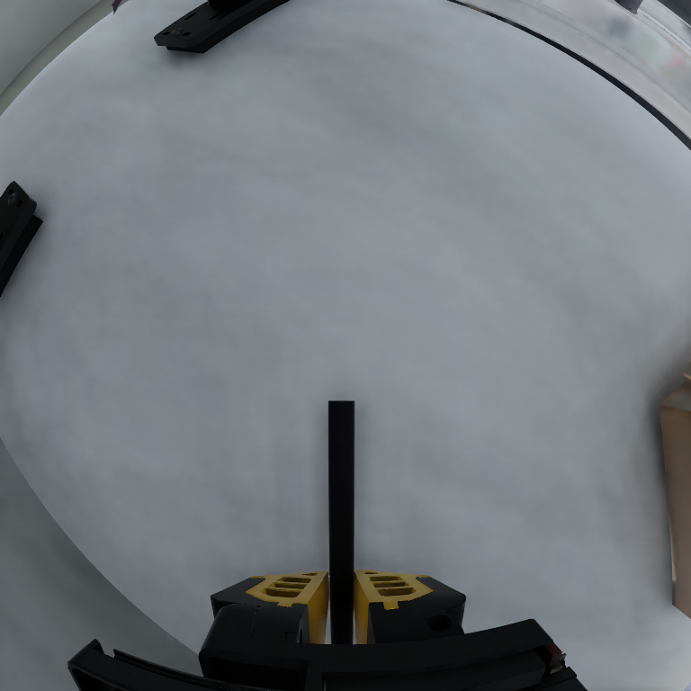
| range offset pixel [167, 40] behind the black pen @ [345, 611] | 8.8 cm |
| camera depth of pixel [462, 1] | 22.3 cm |
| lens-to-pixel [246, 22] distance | 22.4 cm |
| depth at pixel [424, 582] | 8.9 cm |
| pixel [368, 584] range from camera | 9.1 cm |
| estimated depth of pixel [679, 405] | 12.4 cm |
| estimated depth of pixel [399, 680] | 3.9 cm |
